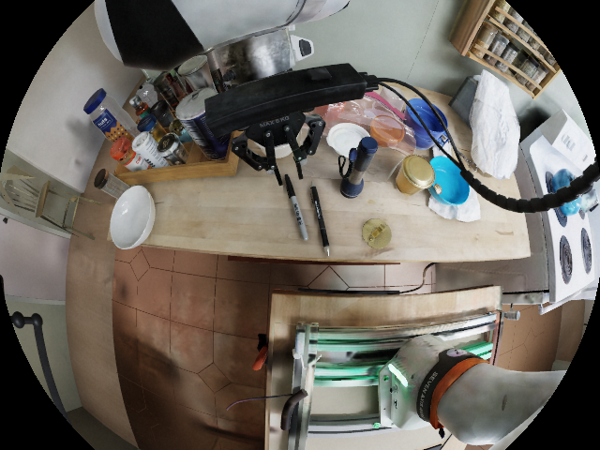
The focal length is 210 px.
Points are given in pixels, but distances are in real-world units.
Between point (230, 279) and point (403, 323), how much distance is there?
1.101 m

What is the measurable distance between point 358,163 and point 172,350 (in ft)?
5.340

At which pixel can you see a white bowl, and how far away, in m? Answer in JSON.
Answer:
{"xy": [130, 233], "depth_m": 0.386}

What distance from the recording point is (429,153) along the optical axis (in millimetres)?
421

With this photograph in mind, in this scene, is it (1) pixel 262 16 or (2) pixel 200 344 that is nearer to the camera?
(1) pixel 262 16

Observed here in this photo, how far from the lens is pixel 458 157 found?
0.155 metres

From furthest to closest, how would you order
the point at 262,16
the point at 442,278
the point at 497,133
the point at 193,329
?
the point at 193,329
the point at 442,278
the point at 497,133
the point at 262,16

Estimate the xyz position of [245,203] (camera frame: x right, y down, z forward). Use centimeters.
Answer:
(-10.8, -4.2, 40.3)

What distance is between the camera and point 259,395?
103.1cm

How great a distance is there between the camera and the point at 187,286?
1.239m

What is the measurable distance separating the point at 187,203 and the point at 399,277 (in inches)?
49.04

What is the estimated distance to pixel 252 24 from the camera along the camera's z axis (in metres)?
0.084

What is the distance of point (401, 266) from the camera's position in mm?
1221

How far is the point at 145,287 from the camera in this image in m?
1.240

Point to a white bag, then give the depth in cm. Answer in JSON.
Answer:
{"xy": [501, 134], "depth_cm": 32.7}

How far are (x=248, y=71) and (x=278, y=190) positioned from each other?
25.6 centimetres

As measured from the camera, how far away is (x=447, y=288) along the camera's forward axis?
1017 millimetres

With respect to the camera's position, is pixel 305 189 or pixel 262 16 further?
pixel 305 189

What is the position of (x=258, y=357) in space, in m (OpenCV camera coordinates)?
(-0.084, 0.266, 0.357)
